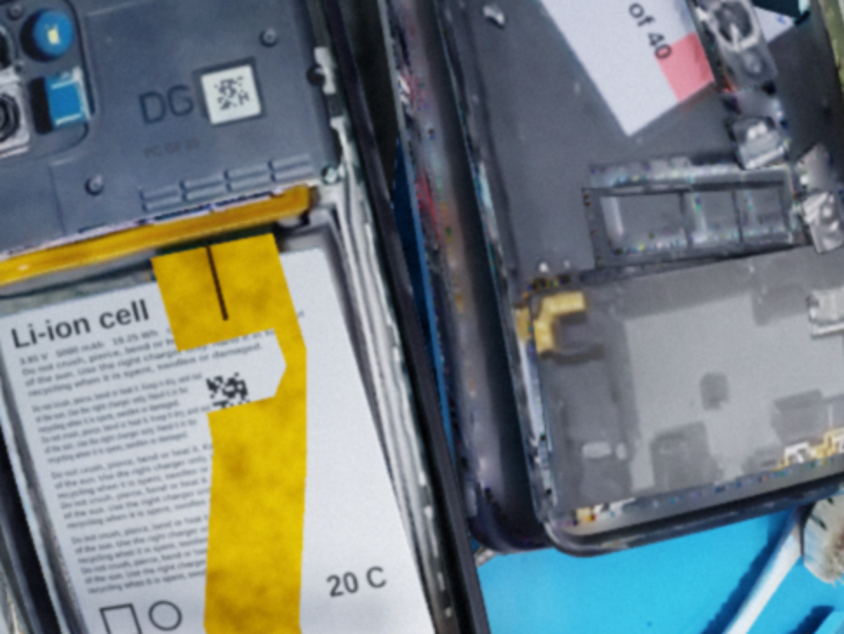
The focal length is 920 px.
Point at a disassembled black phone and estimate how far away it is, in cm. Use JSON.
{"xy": [771, 392], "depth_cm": 15.7}
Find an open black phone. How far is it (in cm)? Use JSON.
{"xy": [256, 263], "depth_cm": 15.7}
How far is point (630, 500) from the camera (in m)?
0.162
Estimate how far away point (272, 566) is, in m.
0.160
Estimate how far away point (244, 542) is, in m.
0.160
